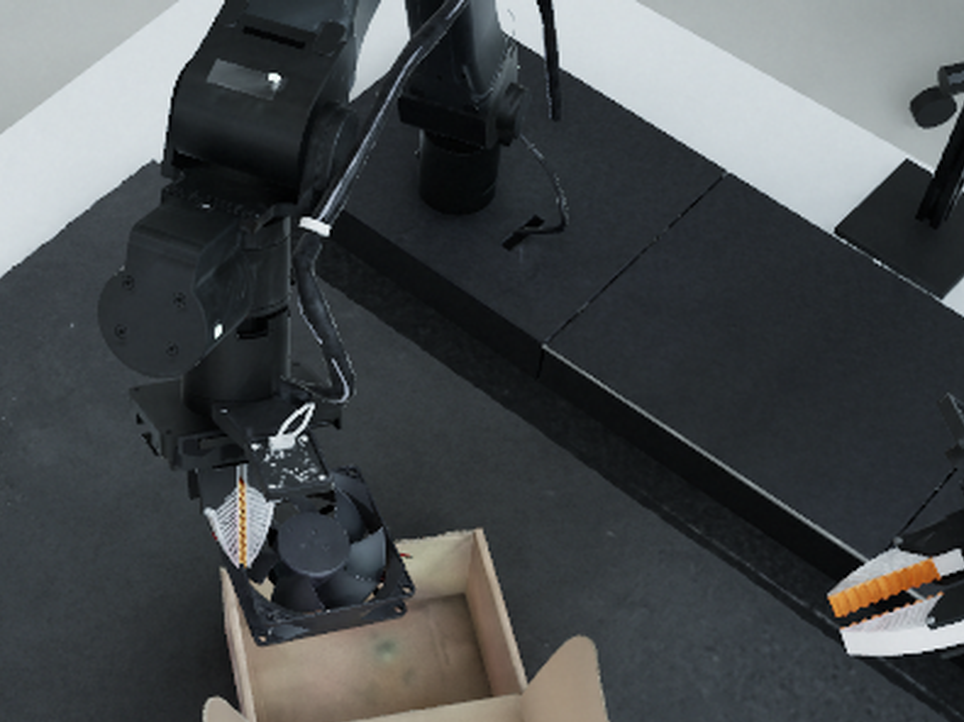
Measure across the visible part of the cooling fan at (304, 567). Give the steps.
Actual span ≈ 9.6 cm
Edges: (237, 594), (390, 533)
Span in the image = √((390 - 237)² + (594 - 533)²) = 165 px
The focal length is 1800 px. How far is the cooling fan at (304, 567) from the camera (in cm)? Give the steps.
Distance from the camera = focal length · actual span / span in the image = 1800 · 9.6 / 165 = 104.7 cm
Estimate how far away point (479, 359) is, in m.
1.360
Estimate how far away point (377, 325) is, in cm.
137.7
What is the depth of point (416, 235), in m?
1.368
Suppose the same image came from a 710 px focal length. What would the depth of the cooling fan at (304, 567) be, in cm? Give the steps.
Distance from the camera = focal length · actual span / span in the image = 710 · 9.6 / 165 = 41.3 cm
